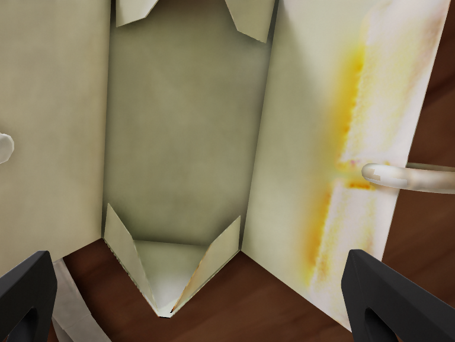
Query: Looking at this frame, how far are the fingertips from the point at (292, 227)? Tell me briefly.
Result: 8.2 centimeters in a straight line.
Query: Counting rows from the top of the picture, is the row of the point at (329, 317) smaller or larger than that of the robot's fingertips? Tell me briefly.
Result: The row number is larger for the point at (329, 317).
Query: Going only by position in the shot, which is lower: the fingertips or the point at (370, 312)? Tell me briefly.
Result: The point at (370, 312) is lower in the shot.
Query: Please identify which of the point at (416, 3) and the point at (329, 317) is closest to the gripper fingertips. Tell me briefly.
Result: Looks like the point at (416, 3).
